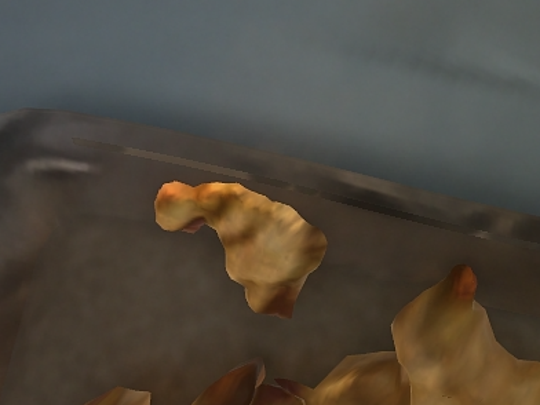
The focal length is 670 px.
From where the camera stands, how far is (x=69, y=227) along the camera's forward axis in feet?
0.684

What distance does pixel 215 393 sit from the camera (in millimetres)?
184

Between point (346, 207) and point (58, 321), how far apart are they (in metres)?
0.095

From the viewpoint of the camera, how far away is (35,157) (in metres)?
0.192

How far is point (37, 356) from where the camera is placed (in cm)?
21.1

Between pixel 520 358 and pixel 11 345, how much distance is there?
148mm

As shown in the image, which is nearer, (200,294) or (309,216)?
(309,216)

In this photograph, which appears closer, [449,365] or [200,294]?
[449,365]

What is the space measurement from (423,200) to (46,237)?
113 mm

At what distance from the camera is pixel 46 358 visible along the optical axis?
0.691ft

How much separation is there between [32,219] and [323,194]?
87 millimetres

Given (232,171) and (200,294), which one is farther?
(200,294)

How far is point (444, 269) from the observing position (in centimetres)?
17.6

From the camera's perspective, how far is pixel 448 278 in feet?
0.571

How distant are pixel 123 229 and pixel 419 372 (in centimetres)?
9.5

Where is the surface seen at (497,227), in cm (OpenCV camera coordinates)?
(5.7, 0.7, 16.2)

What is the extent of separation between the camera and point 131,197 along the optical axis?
19.5 cm

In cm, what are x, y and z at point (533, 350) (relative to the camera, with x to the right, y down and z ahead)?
(7.4, 4.2, 18.1)

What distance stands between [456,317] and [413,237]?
0.024 meters

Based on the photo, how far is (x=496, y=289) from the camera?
0.577 ft

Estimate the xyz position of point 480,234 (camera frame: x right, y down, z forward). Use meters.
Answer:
(0.053, 0.008, 0.164)
